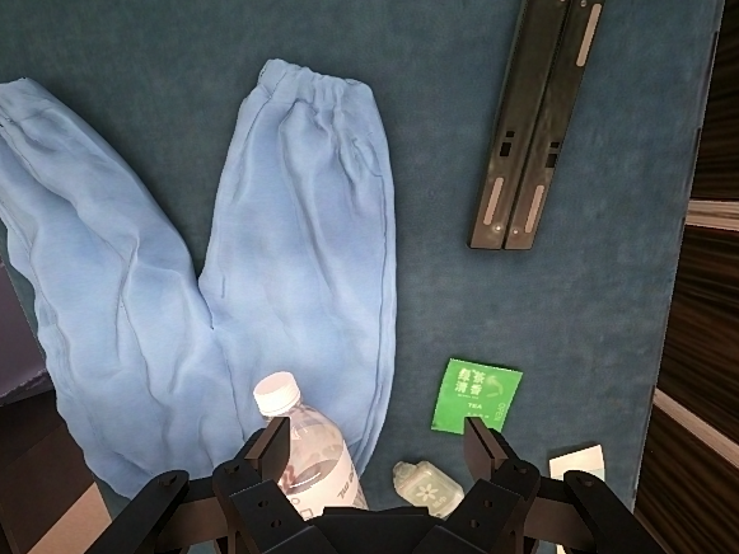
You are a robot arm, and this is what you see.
The range from the camera to the folded stand located at 545,12 is 0.257 m.
The green packet located at 486,389 has a depth from the camera of 0.360 m.
The image puts the surface at 592,447 at a depth of 0.382 m.
